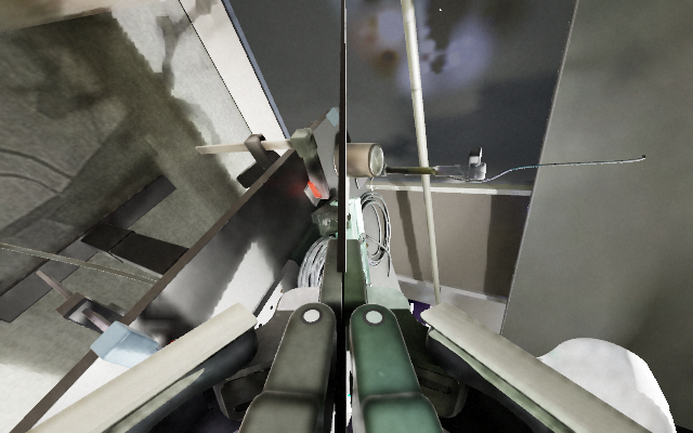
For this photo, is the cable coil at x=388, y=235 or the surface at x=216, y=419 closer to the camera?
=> The surface at x=216, y=419.
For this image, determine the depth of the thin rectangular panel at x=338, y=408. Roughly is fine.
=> 7 cm.
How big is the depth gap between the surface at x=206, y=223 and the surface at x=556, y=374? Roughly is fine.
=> 119 cm.
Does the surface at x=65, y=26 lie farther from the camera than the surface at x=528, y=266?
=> Nope.
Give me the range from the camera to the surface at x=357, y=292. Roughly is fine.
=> 7 cm.
